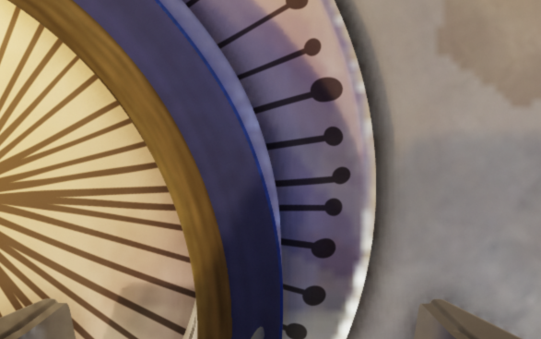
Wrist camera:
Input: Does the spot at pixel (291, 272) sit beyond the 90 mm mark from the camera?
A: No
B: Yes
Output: B: Yes
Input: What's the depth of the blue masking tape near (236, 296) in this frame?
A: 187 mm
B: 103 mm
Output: B: 103 mm
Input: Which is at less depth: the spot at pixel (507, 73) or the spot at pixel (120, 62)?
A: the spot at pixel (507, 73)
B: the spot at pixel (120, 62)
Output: B: the spot at pixel (120, 62)
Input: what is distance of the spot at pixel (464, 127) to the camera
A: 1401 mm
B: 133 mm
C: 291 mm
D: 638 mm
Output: B: 133 mm
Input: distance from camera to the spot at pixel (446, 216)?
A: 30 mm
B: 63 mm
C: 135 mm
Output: C: 135 mm
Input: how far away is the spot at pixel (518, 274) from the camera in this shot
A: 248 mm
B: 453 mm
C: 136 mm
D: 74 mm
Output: C: 136 mm
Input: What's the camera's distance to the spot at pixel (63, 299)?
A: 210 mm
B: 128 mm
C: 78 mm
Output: B: 128 mm
